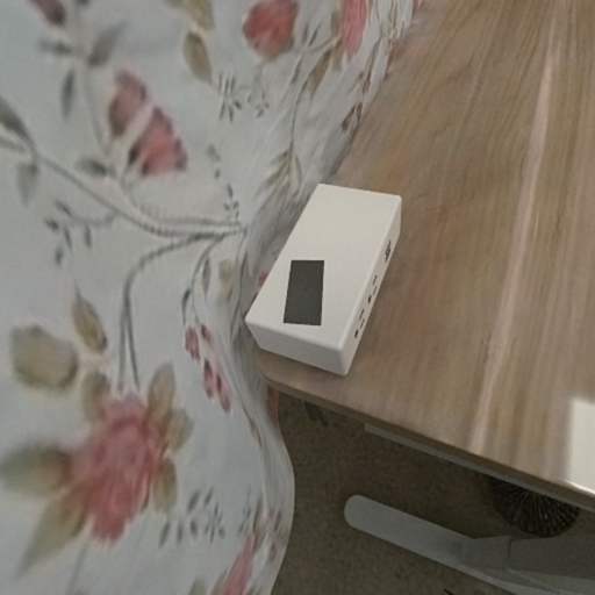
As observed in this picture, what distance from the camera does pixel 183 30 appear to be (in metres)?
0.203

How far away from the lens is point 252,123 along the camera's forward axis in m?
0.285

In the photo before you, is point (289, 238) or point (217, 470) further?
point (289, 238)

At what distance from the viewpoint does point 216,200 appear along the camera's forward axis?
0.258m

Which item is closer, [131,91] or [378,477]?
[131,91]

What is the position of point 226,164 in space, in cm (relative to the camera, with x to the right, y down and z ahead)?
(-4.7, -8.8, 26.1)

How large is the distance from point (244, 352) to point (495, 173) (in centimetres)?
28.2

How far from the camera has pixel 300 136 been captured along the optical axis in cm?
34.3

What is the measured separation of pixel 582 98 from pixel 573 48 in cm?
9.7

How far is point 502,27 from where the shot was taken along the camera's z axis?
1.626ft

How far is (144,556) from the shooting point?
17.6 centimetres

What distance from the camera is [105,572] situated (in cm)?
15.0

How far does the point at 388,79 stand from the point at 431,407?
15.58 inches

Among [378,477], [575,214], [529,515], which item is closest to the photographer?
[575,214]

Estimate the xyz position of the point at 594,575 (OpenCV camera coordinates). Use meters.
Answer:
(0.274, 0.257, 0.363)

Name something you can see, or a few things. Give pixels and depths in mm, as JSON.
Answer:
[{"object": "white box", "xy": [314, 260], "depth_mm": 281}]

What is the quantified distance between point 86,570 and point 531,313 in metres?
0.298

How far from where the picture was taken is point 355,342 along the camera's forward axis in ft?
0.899
